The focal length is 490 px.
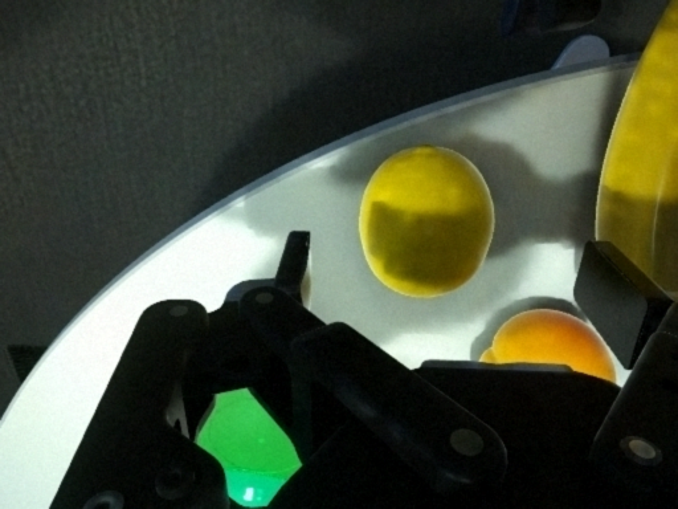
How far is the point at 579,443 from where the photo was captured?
0.262 feet

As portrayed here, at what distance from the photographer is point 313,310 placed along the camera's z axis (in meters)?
0.254

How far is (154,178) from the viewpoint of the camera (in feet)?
3.297

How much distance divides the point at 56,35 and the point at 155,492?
40.81 inches

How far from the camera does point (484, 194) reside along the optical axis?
0.180 meters

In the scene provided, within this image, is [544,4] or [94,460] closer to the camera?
[94,460]

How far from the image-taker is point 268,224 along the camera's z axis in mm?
232

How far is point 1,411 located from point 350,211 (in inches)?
59.08

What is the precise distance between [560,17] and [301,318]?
156 mm

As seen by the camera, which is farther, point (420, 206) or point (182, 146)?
point (182, 146)

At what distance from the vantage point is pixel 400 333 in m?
0.259

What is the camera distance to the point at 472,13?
0.849m

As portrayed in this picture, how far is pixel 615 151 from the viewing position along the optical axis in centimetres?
18.8

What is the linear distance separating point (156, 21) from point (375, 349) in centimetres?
94.6

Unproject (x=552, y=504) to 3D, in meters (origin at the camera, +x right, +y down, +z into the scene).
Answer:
(0.031, 0.036, 0.070)

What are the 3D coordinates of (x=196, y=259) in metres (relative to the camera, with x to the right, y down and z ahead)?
(-0.070, 0.002, 0.242)

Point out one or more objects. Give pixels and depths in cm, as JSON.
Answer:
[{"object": "toy lemon", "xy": [423, 229], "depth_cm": 17.3}]

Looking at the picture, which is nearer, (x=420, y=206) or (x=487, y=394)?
(x=487, y=394)
